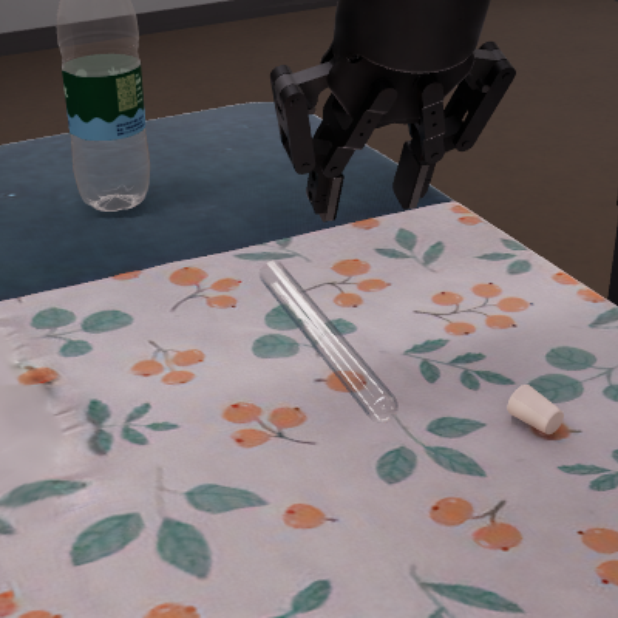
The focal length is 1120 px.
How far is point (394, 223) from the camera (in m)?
0.909
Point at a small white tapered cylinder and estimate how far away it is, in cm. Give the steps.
Position in the image: (526, 399)
Edge pixels: (512, 393), (557, 428)
Size in pixels = √((557 - 512)² + (428 - 393)²) = 57 px
Actual size ≈ 3.2 cm
Depth = focal length × actual size / size in pixels = 1120 × 3.2 / 57 = 62.9 cm
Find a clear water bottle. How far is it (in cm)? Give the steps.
Position in the image: (102, 93)
Edge pixels: (66, 107), (143, 101)
Size in pixels = √((143 - 66)² + (107 - 101)²) = 77 px
Actual size ≈ 6.2 cm
Depth = focal length × actual size / size in pixels = 1120 × 6.2 / 77 = 90.2 cm
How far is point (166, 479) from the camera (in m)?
0.622
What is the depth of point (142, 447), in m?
0.650
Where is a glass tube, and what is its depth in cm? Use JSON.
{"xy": [309, 320], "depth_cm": 73.6}
